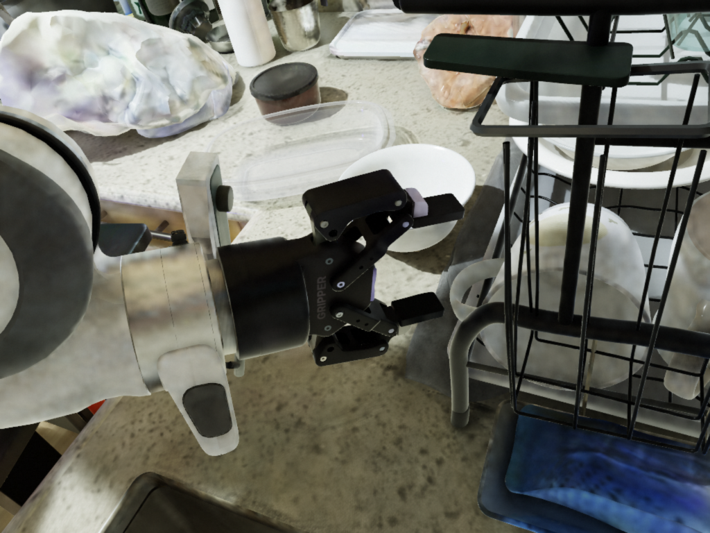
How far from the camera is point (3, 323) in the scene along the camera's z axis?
0.212 meters

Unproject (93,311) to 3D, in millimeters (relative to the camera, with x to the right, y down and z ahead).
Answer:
(-143, 25, 315)

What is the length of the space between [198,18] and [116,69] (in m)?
0.375

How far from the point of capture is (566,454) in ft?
1.115

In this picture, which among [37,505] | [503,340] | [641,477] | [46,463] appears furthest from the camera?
[46,463]

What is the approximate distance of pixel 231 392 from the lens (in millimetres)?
532

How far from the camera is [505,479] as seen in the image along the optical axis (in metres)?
0.347

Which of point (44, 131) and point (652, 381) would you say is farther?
point (652, 381)

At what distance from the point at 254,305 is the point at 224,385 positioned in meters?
0.050

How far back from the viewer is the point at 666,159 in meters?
0.527

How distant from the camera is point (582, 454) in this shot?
0.335 m

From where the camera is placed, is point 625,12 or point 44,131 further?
point 44,131

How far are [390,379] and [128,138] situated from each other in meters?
0.658

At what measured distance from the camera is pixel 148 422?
1.718 ft

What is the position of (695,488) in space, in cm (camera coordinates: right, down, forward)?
(18.6, 12.1, 31.4)

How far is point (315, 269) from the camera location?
363 millimetres

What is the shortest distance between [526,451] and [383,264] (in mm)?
294
